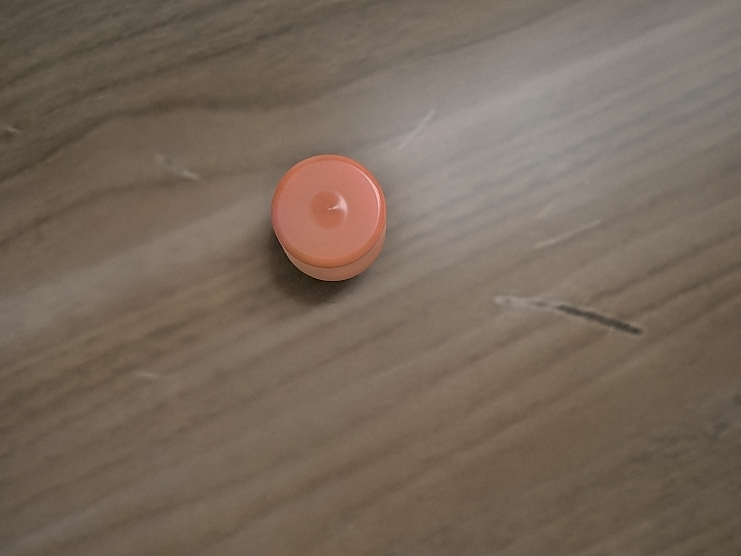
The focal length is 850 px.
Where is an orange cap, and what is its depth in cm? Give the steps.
Position in the image: (307, 223)
Endpoints: (271, 217), (385, 217)
Apparent span = 385 - 271 = 114 px
True span: about 2.6 cm
Distance from the camera = focal length * true span / apparent span = 850 * 2.6 / 114 = 19.4 cm
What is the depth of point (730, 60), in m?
0.223
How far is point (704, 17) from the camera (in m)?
0.224
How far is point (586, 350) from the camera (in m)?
0.214
